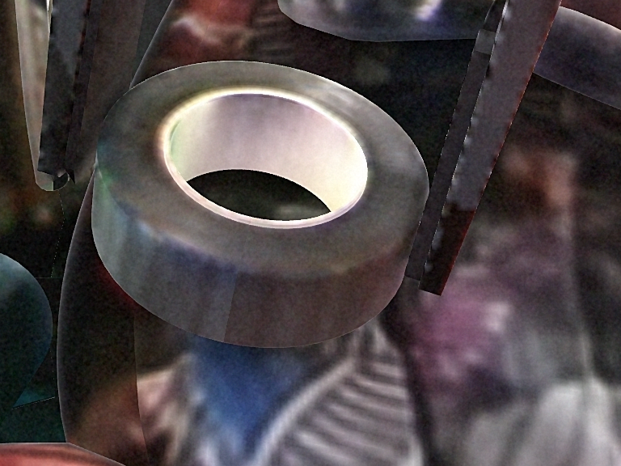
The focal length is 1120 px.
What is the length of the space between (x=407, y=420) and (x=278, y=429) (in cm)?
2.7

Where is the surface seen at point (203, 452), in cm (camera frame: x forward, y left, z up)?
(19.6, 1.9, -3.9)

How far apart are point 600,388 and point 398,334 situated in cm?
4.3

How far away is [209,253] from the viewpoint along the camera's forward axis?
18.2cm

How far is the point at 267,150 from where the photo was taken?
227 millimetres

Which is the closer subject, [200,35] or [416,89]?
[416,89]

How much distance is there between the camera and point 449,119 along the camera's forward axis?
262 mm

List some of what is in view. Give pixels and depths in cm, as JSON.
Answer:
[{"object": "electrical tape roll", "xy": [347, 141], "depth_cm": 21.5}]

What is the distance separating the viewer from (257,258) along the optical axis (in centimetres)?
18.4

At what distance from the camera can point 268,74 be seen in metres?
0.226

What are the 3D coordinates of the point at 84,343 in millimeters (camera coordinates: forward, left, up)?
(219, 44, -22)

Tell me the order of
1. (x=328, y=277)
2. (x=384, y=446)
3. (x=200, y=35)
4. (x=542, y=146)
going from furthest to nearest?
(x=200, y=35) → (x=542, y=146) → (x=384, y=446) → (x=328, y=277)

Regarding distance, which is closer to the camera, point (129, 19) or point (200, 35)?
point (129, 19)

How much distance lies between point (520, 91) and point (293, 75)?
6.2cm

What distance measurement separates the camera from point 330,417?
0.668 feet

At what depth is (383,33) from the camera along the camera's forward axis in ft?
0.878

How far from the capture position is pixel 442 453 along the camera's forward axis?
8.26 inches

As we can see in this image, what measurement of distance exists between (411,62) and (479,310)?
7.0 centimetres
